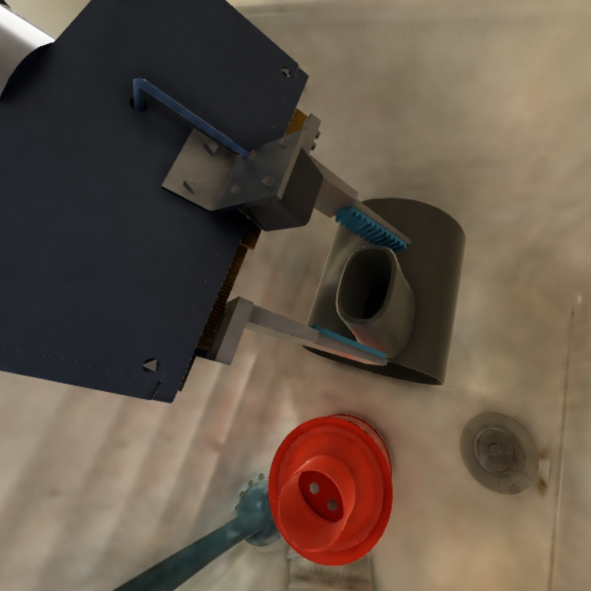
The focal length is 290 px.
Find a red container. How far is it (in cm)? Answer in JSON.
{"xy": [358, 519], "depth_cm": 21.7}
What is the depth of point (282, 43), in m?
0.23
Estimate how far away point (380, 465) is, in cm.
23.5
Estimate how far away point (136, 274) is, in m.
0.09
